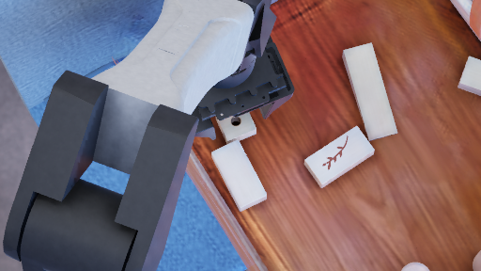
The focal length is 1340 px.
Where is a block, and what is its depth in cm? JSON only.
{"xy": [336, 151], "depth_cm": 126.8}
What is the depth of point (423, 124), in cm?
129.0
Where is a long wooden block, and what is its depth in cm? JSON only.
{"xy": [370, 102], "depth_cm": 128.9}
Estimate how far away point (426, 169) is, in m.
1.277
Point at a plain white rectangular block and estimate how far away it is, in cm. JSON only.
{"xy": [235, 156], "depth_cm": 126.7}
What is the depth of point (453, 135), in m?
1.287
